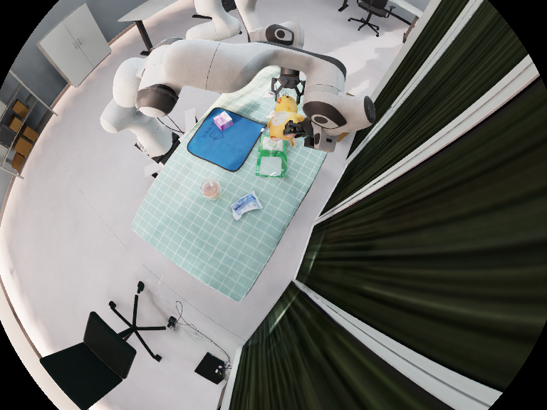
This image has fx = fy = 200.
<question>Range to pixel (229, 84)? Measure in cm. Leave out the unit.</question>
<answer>34.1</answer>
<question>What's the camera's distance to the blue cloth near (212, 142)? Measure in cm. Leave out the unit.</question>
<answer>89.4</answer>
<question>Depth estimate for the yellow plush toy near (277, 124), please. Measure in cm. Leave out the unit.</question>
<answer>69.8</answer>
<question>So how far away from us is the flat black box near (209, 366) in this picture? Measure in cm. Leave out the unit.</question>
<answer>123.3</answer>
